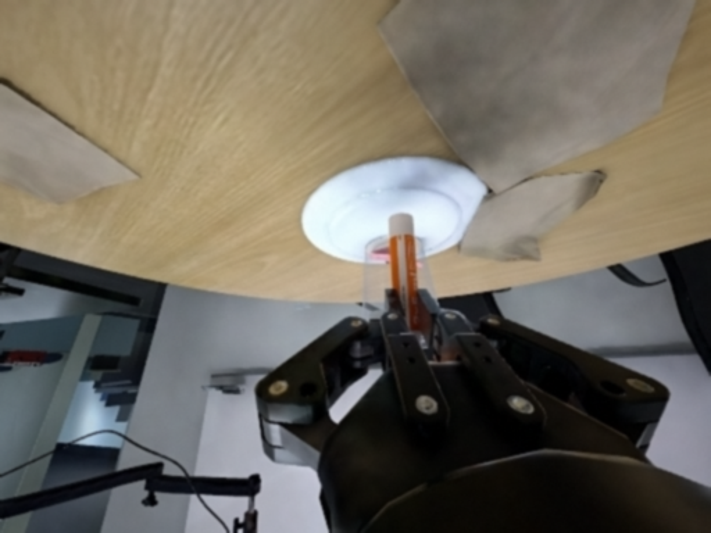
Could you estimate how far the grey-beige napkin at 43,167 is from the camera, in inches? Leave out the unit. 6.9
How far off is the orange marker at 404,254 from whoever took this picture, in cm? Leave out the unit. 16.8
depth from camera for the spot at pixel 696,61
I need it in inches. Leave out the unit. 5.1
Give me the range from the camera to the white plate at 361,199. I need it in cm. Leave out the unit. 21.2
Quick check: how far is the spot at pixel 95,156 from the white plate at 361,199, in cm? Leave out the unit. 19.0
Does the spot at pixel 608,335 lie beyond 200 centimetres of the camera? Nope
